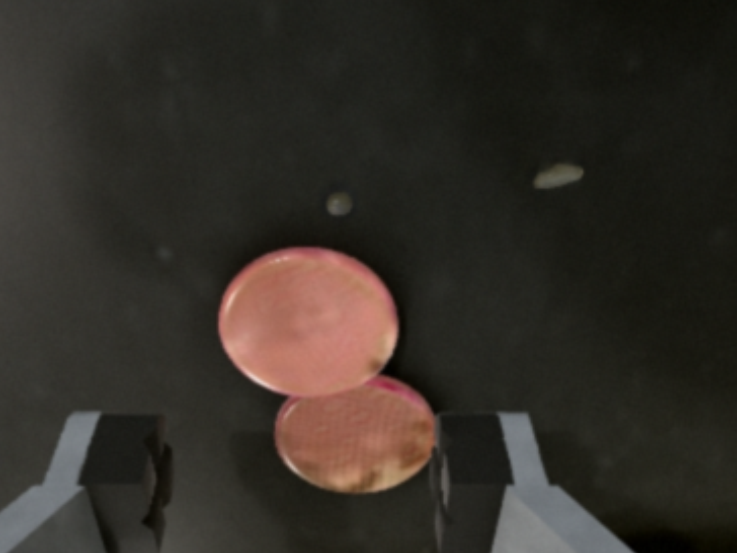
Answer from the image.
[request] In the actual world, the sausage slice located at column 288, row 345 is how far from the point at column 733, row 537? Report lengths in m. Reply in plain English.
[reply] roughly 0.125 m
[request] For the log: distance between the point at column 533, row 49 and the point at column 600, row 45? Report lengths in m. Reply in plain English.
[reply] I get 0.010 m.
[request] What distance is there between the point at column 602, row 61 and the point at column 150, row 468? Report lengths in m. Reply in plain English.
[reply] Just about 0.093 m.
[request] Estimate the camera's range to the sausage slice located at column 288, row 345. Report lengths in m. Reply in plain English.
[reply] About 0.146 m from the camera.
